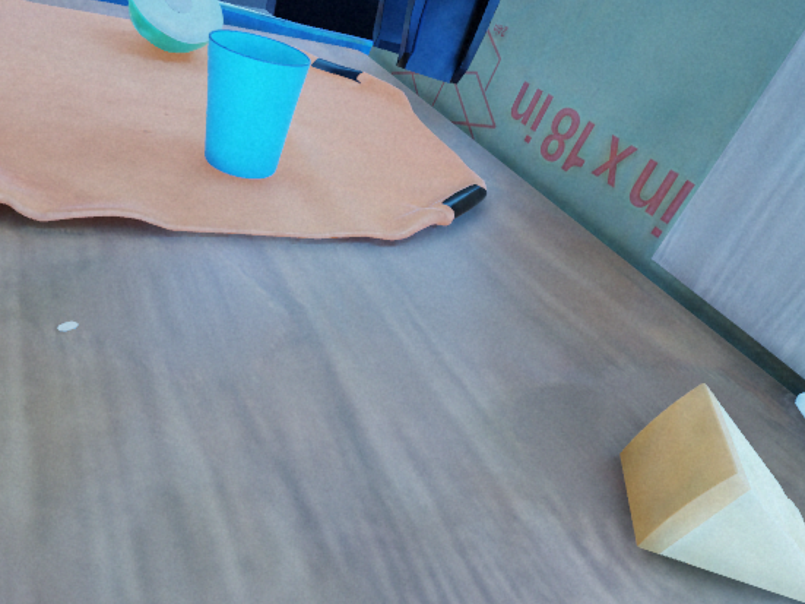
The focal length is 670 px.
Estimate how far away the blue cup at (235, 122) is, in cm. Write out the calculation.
Actual size ≈ 6.3 cm
Opposite edges: (220, 170), (263, 36)
Size in the image = √((263 - 220)² + (170 - 36)²) = 141 px
Depth = focal length × actual size / size in the image = 670 × 6.3 / 141 = 29.9 cm
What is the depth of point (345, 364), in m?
0.207
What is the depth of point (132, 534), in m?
0.139
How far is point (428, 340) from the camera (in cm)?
23.2
